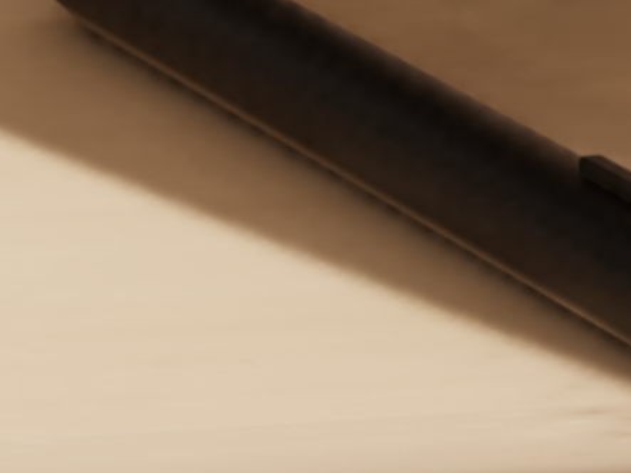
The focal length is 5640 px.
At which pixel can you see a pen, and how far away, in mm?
(549,215), 591 mm

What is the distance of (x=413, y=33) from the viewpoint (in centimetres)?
69.6

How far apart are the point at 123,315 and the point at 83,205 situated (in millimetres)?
37

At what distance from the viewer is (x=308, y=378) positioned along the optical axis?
22.63 inches

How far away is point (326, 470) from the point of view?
0.555 meters

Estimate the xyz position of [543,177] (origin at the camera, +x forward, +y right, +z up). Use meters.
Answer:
(0.596, 0.024, 0.006)

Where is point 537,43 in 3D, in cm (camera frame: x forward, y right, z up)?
(69.3, 2.7, 2.4)

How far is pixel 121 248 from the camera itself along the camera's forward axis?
0.613 metres

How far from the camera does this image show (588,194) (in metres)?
0.589

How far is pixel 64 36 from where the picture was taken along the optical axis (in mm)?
691

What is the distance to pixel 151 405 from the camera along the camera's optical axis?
566 mm

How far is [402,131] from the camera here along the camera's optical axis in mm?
618
